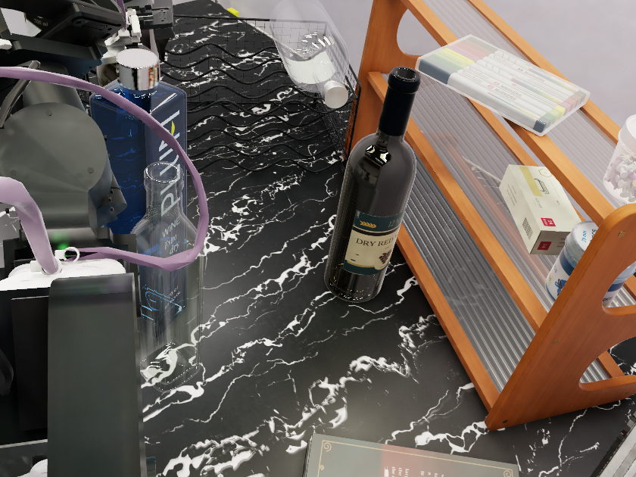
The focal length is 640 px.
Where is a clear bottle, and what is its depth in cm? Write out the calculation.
Pixel: (314, 58)
Edges: (281, 59), (336, 29)
Span in pixels = √((336 − 281)² + (59 − 29)²) = 63 px
Actual span ≈ 8.7 cm
Depth = focal length × actual span ÷ span in pixels = 640 × 8.7 ÷ 63 = 88.4 cm
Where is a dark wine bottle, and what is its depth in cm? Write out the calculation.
Pixel: (363, 246)
Edges: (344, 174), (410, 194)
Span in pixels = √((410 − 344)² + (194 − 174)²) = 69 px
Actual span ≈ 7.3 cm
Depth = focal length × actual span ÷ span in pixels = 640 × 7.3 ÷ 69 = 67.7 cm
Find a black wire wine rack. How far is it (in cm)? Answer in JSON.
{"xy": [322, 115], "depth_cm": 103.4}
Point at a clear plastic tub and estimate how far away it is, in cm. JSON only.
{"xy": [632, 187], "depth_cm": 50.7}
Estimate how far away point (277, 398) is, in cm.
66.5
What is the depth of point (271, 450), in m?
0.621
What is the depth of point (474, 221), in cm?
68.3
